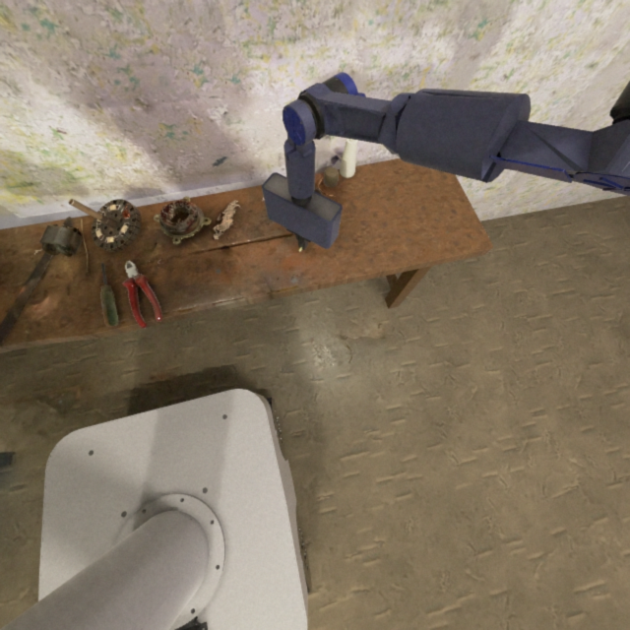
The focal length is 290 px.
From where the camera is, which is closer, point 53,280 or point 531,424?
point 53,280

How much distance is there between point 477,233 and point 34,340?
1.085m

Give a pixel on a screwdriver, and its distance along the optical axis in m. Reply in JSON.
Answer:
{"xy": [104, 296], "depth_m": 0.641}

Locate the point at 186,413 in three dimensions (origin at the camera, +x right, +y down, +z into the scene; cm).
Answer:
(-33.2, 25.6, 73.9)

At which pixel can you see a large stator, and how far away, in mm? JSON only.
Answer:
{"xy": [165, 223], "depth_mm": 683}

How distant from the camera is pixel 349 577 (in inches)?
34.98

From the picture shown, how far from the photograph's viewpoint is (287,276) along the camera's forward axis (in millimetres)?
696

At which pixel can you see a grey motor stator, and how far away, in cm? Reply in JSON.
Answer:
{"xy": [127, 223], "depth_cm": 68.5}

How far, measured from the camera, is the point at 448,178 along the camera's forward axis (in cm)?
80.6

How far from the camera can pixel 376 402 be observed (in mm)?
1061

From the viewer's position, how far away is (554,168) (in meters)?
0.206

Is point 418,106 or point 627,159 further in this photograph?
point 418,106

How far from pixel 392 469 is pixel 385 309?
58.9 centimetres

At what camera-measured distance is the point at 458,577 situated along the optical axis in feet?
2.935

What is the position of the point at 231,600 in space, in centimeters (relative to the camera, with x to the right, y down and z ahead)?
(-18.0, 61.9, 61.8)

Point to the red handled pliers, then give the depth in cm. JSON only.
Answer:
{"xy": [141, 279], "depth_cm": 65.6}

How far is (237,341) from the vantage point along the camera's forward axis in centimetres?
112.5

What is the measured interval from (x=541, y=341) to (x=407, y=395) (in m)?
0.608

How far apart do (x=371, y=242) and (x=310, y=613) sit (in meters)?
1.101

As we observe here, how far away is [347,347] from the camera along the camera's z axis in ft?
3.693

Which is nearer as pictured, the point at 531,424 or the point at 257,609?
the point at 257,609
